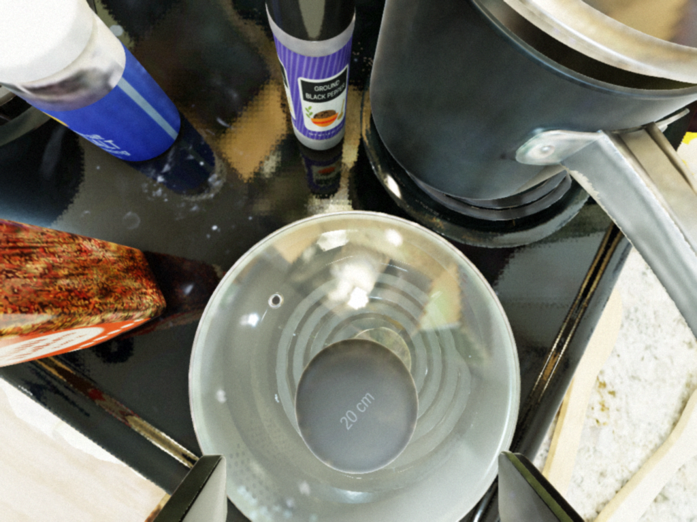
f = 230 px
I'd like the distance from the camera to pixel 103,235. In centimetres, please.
The camera is 17.8 centimetres from pixel 103,235.
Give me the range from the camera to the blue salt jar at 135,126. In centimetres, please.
16.0 centimetres.
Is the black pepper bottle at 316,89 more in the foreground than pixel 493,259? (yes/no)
yes
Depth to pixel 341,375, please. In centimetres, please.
9.5 centimetres or so.
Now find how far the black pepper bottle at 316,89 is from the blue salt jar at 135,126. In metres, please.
Just about 0.132 metres.
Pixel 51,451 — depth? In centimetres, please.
92.0 centimetres from the camera.
